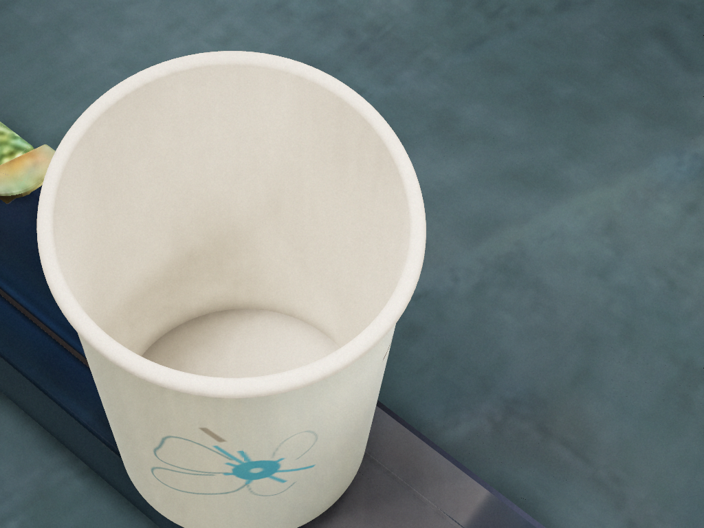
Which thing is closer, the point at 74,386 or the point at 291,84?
the point at 291,84

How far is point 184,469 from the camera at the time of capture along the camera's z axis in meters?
0.277

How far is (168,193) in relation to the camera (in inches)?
11.76

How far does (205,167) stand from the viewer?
0.298m

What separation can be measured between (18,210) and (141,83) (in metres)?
0.093

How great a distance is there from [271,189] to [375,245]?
0.028 meters

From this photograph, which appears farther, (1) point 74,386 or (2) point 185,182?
(1) point 74,386

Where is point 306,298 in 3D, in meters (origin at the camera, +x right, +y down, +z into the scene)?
(-0.010, 0.008, 0.326)

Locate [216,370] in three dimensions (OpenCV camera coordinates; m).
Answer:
(-0.030, 0.024, 0.325)

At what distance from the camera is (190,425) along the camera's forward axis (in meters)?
0.256

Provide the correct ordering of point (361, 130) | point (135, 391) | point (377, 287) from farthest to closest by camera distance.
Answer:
point (377, 287)
point (361, 130)
point (135, 391)

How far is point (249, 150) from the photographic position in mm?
295

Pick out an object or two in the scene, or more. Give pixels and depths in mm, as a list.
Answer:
- white paper cup [303,208]: 304 mm

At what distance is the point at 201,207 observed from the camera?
306 mm

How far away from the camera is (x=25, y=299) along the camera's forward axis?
0.340 metres

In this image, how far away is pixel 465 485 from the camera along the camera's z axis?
317 millimetres

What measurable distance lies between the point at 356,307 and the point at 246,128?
1.85 inches

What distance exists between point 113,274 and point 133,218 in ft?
0.041
